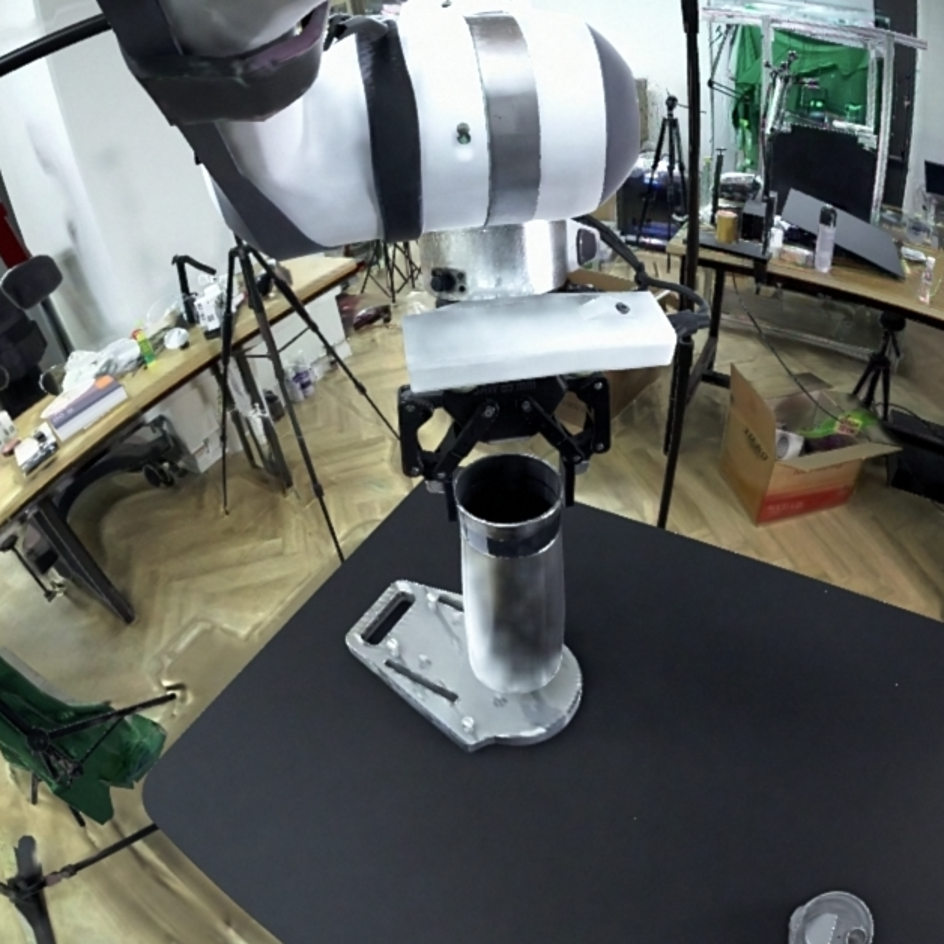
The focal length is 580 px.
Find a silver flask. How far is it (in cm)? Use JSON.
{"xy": [529, 629], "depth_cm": 47.2}
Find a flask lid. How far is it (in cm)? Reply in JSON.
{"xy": [824, 937], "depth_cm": 33.7}
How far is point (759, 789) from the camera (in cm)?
48.2
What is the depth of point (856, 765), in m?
0.47
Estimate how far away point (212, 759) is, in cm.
59.6
